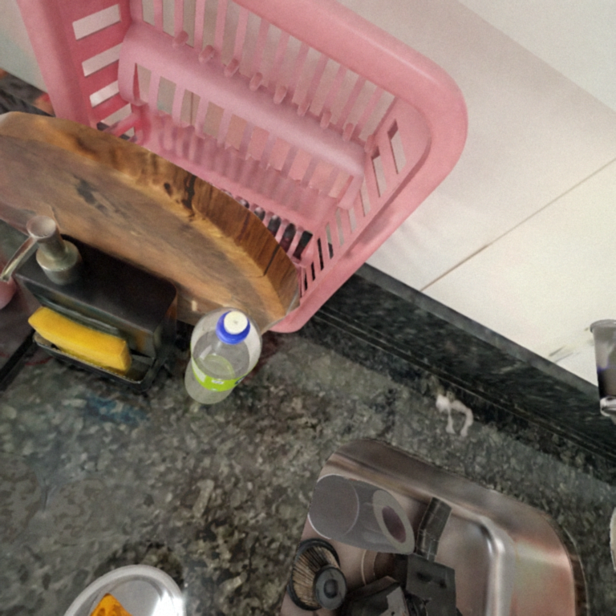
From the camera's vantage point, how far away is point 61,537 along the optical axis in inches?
14.14

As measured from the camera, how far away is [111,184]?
226mm

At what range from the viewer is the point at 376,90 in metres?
0.26

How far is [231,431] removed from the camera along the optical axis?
453 millimetres

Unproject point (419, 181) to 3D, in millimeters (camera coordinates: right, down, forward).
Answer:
(74, -84, 231)

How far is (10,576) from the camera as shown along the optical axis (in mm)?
337

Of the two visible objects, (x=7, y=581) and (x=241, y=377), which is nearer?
(x=241, y=377)

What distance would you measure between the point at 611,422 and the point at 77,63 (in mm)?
811

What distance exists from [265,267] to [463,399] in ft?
1.60

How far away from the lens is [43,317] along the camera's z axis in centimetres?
32.5

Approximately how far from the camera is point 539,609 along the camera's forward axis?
0.58 m

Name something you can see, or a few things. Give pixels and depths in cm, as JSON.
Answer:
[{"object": "pink dish rack", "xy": [58, 50], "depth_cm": 22.5}, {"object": "clear bottle", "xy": [216, 367], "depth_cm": 28.4}]

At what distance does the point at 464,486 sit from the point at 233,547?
396 millimetres

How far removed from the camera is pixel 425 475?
0.59 metres

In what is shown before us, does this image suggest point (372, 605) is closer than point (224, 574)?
No

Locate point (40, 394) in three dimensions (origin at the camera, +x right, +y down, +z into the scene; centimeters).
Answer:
(-30.9, 10.0, 39.9)

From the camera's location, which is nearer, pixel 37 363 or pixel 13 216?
pixel 13 216

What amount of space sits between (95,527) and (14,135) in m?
0.38
